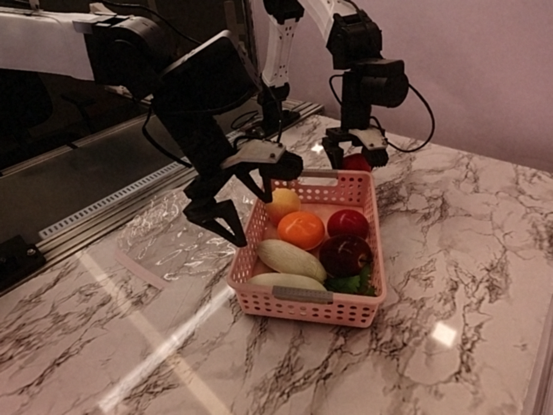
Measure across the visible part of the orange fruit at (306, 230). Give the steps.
True span ≈ 8.2 cm
Edge pixels: (280, 219), (323, 238)
Span in the image = √((323 − 280)² + (238 − 219)²) = 47 px
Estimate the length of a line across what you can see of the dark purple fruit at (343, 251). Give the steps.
True span ≈ 6.7 cm
Edge pixels: (341, 234), (348, 277)
Span in the image = √((348 − 341)² + (277 − 234)²) = 44 px
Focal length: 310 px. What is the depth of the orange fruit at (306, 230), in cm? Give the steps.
Depth = focal length × true span / span in the image = 310 × 8.2 / 47 = 54.1 cm
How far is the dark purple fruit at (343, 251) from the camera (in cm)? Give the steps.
Depth = focal length × true span / span in the image = 310 × 6.7 / 44 = 47.2 cm
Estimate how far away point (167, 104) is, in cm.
35.1
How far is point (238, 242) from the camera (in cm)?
41.3
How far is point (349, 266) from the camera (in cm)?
46.0
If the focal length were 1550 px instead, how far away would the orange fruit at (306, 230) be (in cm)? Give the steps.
Depth = focal length × true span / span in the image = 1550 × 8.2 / 47 = 270.4 cm
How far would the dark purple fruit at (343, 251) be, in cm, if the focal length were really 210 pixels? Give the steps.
Depth = focal length × true span / span in the image = 210 × 6.7 / 44 = 32.0 cm
